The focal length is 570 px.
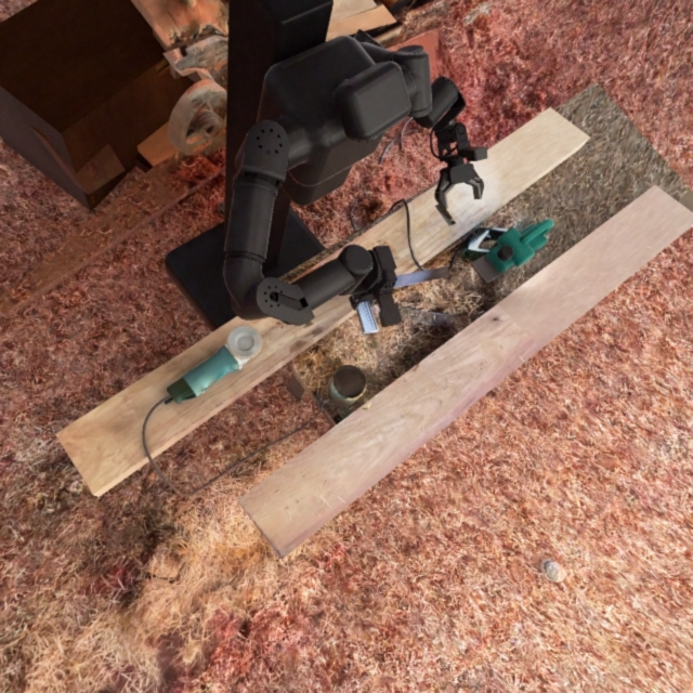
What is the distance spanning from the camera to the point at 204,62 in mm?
2182

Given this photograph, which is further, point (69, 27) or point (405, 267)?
point (69, 27)

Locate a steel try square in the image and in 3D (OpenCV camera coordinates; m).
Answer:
(416, 279), at (0.198, -0.189, 1.618)

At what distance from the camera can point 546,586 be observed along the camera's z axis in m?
2.307

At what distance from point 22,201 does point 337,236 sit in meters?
1.338

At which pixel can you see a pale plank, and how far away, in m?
(482, 349), 1.637 m

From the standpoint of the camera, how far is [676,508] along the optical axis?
254.1 centimetres

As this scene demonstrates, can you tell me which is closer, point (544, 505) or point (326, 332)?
point (326, 332)

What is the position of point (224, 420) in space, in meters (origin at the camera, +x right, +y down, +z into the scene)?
(-0.472, 0.287, 2.207)

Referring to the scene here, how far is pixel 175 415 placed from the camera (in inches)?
55.41

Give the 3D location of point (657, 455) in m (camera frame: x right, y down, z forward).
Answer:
(1.428, 0.499, 2.611)

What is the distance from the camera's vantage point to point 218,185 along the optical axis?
256.8 centimetres

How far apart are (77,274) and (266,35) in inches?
59.37

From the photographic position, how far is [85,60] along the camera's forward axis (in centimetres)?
208.5

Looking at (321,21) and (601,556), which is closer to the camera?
(321,21)

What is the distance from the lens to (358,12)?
8.308ft

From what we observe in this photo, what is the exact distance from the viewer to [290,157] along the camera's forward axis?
118.0cm

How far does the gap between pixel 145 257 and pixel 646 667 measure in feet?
8.677

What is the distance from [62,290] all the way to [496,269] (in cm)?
168.5
